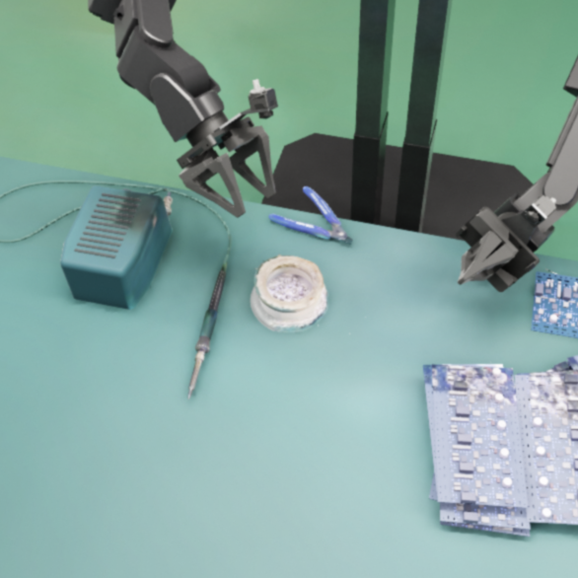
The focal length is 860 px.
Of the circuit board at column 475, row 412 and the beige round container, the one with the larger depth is the beige round container.
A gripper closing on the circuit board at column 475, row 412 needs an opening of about 0.3 feet.
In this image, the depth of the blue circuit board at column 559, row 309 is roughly 4.0 feet.
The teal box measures 0.5 feet across.
